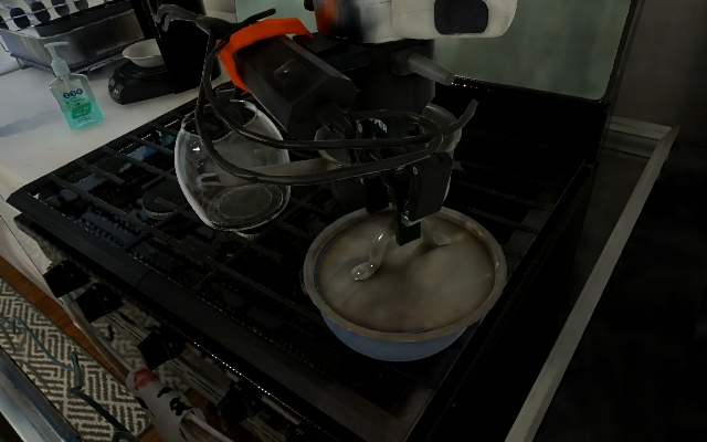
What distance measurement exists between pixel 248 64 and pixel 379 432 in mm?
319

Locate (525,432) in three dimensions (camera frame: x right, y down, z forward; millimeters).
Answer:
(148, 183, 416)

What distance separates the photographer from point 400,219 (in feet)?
1.312

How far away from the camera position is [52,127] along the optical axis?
1.052 metres

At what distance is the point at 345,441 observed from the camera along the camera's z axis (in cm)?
45.4

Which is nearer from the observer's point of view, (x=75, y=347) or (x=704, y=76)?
(x=704, y=76)

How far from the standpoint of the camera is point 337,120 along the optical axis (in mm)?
240

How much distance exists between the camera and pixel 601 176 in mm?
896

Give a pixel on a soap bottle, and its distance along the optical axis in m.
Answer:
[85, 115], 1.017 m

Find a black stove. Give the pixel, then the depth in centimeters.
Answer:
(363, 414), 43.2 centimeters

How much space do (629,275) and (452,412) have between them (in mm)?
280

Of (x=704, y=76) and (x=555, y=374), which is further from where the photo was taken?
(x=704, y=76)

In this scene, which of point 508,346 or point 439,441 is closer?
point 439,441

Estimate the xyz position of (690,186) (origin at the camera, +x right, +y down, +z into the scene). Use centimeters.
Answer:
(48.9, -5.0, 69.8)

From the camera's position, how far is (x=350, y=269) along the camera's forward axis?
0.464 m

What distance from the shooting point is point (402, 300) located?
0.428 metres

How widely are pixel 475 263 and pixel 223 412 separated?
0.326 meters

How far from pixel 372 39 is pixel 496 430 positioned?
725 millimetres

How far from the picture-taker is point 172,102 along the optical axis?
1.100 metres

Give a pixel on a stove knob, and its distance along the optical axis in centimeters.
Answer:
(95, 300), 71.1 centimeters

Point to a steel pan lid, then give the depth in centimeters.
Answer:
[423, 281], 44.0 centimeters
